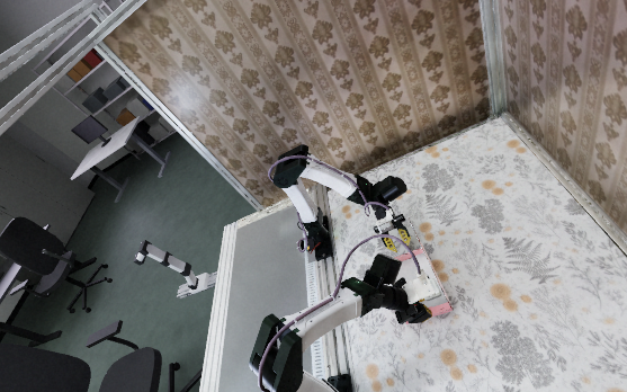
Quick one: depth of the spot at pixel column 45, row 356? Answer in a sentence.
From the viewpoint of this photo, the spot at pixel column 45, row 356 is 158 cm away.

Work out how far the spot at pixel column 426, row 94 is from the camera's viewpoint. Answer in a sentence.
Measured from the camera, the spot at pixel column 426, row 94 is 121 cm away.

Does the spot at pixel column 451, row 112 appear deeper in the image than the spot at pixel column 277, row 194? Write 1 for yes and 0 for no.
0

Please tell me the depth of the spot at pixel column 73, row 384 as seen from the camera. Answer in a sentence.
Measured from the camera, the spot at pixel column 73, row 384 is 160 cm away.

